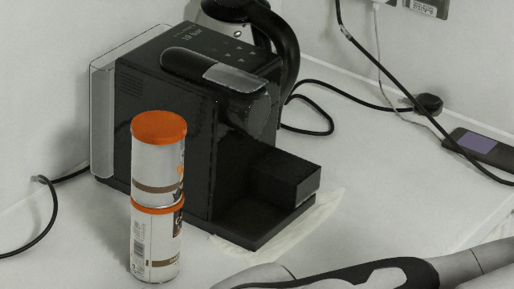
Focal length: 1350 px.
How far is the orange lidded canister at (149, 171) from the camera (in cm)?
184.3
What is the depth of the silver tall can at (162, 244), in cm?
194.4
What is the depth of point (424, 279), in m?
1.451
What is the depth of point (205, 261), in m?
1.998
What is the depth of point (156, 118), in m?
1.855
